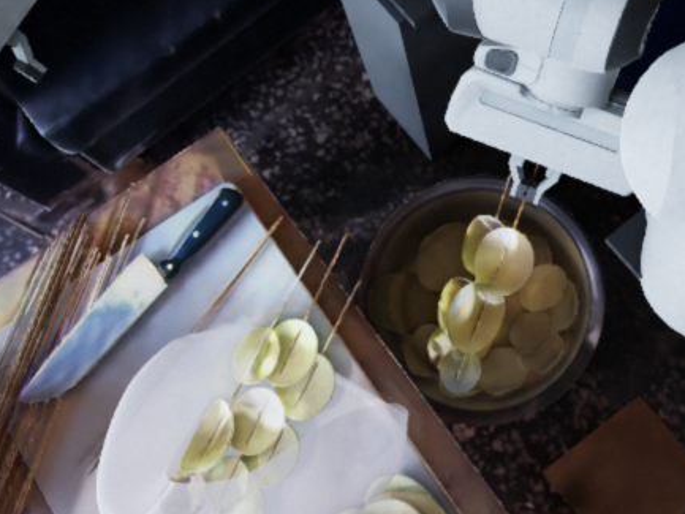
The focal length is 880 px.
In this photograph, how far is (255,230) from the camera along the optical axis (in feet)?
2.887

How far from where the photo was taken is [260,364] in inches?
32.84

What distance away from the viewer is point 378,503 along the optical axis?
77.1 centimetres

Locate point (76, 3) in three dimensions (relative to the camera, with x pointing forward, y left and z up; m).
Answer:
(1.083, 0.314, 0.300)

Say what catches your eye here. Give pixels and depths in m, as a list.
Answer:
- translucent white sheet (160,405): 0.793 m
- brown rectangular slab (646,513): 1.038 m

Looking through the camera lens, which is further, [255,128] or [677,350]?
[255,128]

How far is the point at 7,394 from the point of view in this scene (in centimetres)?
87.7

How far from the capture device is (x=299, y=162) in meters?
1.356

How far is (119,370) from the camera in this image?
87.3 cm

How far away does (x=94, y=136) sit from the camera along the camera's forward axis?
110.9 cm

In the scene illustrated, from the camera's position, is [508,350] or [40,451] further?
[508,350]

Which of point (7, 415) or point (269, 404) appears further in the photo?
point (7, 415)

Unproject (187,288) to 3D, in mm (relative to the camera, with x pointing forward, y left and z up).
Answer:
(879, 150, -31)

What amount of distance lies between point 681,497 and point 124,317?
685 mm

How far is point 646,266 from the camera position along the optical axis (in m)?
0.782

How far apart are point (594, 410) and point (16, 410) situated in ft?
2.414

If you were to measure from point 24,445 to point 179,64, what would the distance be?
482mm

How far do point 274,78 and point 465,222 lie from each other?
0.486 m
